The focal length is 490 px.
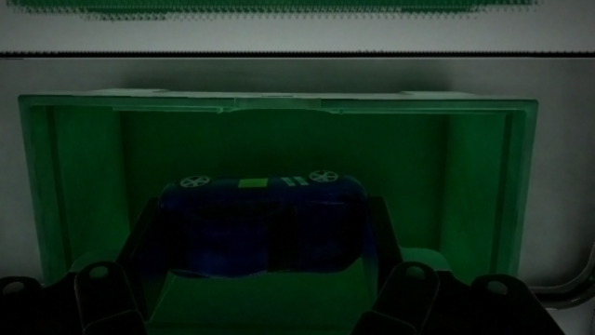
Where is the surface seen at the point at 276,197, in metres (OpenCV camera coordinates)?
(-0.006, 0.009, 0.150)

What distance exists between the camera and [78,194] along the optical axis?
0.156 meters

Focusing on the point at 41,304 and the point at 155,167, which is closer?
the point at 41,304

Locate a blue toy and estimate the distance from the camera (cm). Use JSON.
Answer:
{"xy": [219, 242], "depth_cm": 14.5}

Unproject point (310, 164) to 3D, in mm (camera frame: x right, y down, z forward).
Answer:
(5, -1, 192)

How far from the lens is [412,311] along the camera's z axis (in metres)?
0.110

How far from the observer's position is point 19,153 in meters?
0.196

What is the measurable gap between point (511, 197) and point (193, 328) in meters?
0.106

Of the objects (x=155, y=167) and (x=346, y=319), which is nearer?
(x=346, y=319)

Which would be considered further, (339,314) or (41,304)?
(339,314)

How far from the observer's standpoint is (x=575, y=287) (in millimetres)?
199

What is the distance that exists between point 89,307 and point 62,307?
12 millimetres

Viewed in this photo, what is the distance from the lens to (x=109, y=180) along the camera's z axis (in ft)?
0.587

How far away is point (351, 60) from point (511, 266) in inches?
3.62

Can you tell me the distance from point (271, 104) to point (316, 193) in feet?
0.119

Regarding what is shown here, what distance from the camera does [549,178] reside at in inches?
7.73

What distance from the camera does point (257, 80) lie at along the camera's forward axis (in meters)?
0.188

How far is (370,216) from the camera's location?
0.149m
